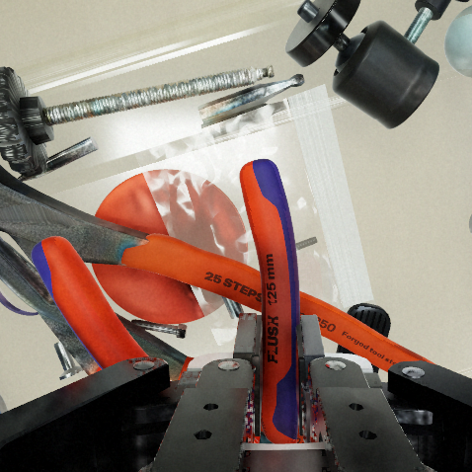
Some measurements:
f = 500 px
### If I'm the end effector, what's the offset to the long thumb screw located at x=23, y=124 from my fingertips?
Left 8.5 cm, then up 7.0 cm, then forward 1.6 cm

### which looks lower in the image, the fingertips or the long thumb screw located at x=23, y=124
The fingertips

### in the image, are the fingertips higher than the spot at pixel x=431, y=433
Yes

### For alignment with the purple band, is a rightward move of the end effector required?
No

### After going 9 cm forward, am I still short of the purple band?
No

